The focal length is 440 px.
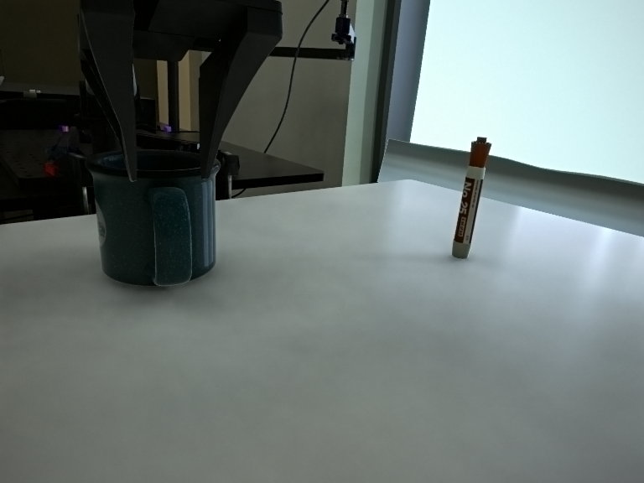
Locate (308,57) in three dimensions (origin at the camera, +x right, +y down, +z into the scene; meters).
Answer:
(-0.032, -0.430, 1.037)

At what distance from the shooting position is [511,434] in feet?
0.76

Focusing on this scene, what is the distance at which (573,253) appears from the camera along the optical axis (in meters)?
0.52

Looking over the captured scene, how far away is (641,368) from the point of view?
0.30m

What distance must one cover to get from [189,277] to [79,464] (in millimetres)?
157

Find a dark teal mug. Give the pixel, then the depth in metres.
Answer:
(175,250), 0.316 metres

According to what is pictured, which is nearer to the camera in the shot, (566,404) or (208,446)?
(208,446)

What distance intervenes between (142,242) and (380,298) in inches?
7.68

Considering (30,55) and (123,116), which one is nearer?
(123,116)

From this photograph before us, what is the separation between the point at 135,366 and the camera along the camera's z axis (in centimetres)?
26.2

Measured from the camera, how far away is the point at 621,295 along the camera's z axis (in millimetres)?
413

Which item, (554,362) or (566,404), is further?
(554,362)

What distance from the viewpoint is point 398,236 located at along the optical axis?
1.740 ft

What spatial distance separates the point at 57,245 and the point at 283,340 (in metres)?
0.27

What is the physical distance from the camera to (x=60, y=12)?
1634 mm

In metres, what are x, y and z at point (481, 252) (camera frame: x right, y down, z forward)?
(0.179, 0.013, 0.498)

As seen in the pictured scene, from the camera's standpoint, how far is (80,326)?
29.7 cm

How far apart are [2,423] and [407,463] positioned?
194 millimetres
